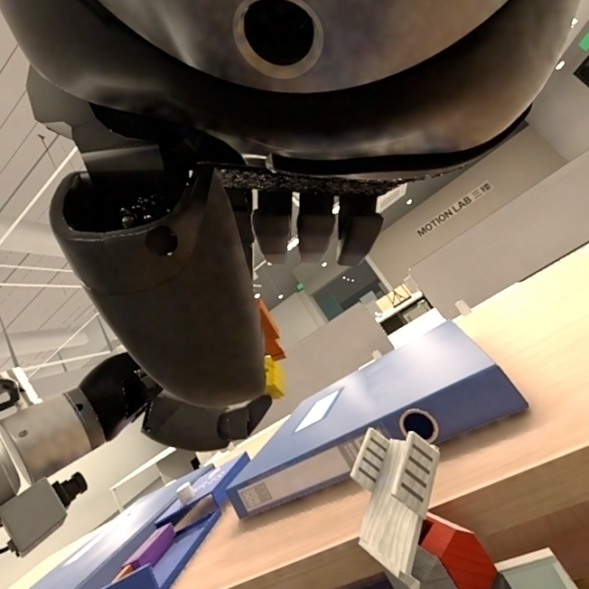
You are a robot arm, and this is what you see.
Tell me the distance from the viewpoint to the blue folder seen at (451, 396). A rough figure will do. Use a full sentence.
The estimated depth of the blue folder seen at (451, 396) from the camera is 19 cm.

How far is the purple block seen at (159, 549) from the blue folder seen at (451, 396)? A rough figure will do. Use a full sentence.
Going straight from the purple block seen at (159, 549) to the blue folder seen at (451, 396) covers 40 cm.

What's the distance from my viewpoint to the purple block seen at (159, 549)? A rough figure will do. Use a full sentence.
From the viewpoint of this photo, the purple block seen at (159, 549) is 32 cm away.

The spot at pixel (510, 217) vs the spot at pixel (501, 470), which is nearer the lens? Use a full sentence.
Between the spot at pixel (510, 217) and the spot at pixel (501, 470), the one closer to the camera is the spot at pixel (501, 470).

